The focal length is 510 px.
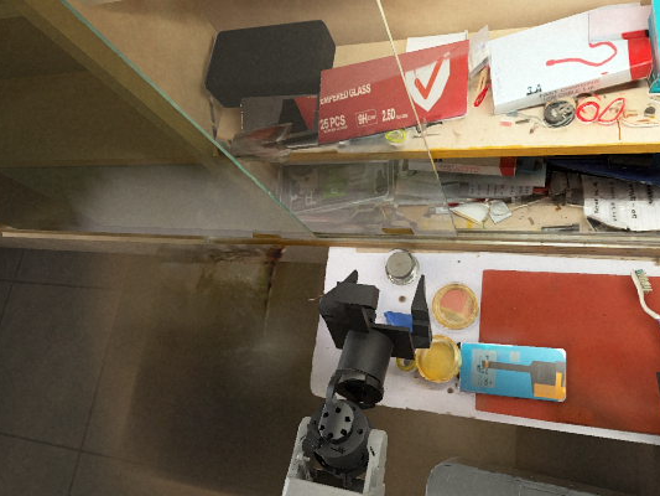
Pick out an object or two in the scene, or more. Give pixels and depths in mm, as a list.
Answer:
- blue phone component [533,377]: 657 mm
- round yellow lid [457,300]: 729 mm
- white cardboard box [566,71]: 506 mm

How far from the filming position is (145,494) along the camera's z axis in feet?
5.120

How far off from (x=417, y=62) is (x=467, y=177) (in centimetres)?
22.8

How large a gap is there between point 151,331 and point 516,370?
1374 mm

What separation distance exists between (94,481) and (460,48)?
1.692 meters

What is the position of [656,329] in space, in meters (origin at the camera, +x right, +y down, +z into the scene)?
(0.418, 0.104, 0.632)

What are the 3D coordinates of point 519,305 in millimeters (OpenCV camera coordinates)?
(265, 80, 698)

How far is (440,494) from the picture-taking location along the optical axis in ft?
3.517

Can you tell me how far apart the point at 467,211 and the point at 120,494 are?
144.6 centimetres

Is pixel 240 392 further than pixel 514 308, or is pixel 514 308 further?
pixel 240 392

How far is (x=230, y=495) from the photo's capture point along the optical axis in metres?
1.470

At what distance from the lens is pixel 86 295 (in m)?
1.884

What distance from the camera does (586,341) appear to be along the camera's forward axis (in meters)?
0.655

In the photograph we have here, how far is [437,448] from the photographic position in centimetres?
132.2

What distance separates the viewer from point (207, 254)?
5.640 ft

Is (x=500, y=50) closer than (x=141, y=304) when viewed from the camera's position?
Yes

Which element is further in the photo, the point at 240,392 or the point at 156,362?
the point at 156,362

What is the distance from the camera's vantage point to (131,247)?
69.92 inches
